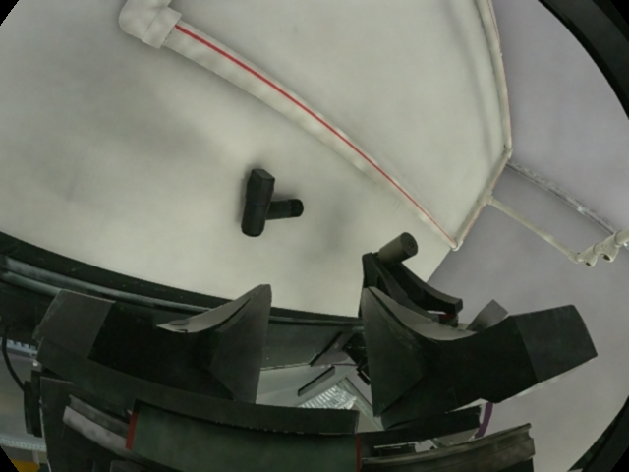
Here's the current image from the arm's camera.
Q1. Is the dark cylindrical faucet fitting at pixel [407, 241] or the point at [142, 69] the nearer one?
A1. It's the point at [142, 69].

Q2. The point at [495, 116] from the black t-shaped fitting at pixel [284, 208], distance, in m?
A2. Just about 0.630 m.

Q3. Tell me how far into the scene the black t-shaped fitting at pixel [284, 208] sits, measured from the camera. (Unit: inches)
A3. Somewhere near 10.2 in.

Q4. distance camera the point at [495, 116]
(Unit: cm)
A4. It's about 51.4 cm away.

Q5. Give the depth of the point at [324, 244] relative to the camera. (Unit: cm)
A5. Roughly 36.3 cm from the viewpoint.

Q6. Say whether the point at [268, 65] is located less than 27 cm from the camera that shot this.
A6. Yes.

